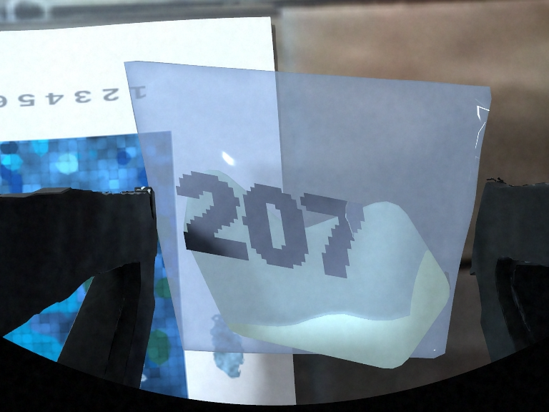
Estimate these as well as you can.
The spot at (297, 340) lies at roughly 0.098 meters from the camera.
distance from the spot at (474, 265) to the spot at (162, 263) is roughly 0.090 meters
The camera sees the spot at (45, 121) at a depth of 0.161 meters.
Between the spot at (162, 263) and the spot at (437, 277), the one closer to the camera is the spot at (437, 277).
Between the spot at (321, 212) and the spot at (45, 121), the distance is 0.098 meters.
